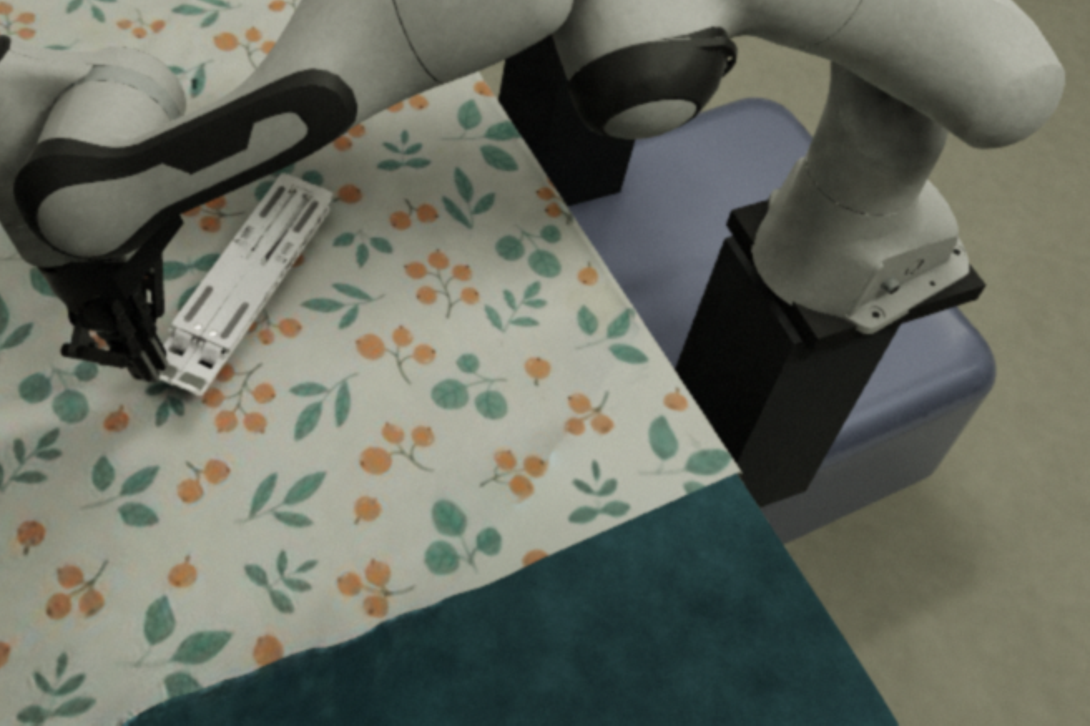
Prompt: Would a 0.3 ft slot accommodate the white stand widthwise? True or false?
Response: true

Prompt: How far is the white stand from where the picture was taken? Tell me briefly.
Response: Roughly 4.5 ft from the viewpoint.

